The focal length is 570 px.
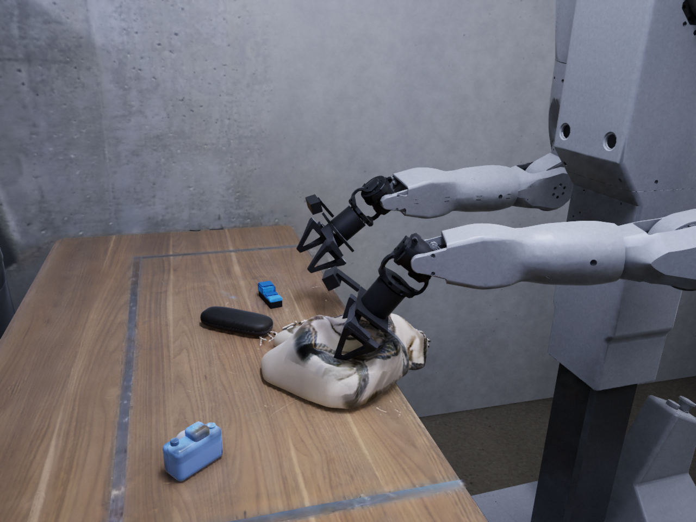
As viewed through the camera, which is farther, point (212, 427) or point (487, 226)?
point (487, 226)

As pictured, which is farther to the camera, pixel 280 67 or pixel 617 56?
pixel 280 67

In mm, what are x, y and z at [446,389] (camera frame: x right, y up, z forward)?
(410, -535, 2359)

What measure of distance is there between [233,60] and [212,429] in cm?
124.3

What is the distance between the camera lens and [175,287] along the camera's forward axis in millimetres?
1412

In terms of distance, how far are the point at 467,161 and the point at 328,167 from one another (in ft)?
1.680

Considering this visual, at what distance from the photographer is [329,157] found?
6.209 feet

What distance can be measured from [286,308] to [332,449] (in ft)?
1.657

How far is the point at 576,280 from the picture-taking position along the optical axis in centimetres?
90.2

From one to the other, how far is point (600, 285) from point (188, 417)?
79.9 centimetres

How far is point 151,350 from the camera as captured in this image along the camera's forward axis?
1123 millimetres

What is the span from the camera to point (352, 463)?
833mm

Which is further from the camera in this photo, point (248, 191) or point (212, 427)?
point (248, 191)

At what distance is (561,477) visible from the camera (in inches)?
51.11

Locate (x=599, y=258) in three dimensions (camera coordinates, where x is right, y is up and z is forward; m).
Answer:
(0.389, 0.005, 0.878)

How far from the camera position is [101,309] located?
1.287 m

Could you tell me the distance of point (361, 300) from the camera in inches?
38.33
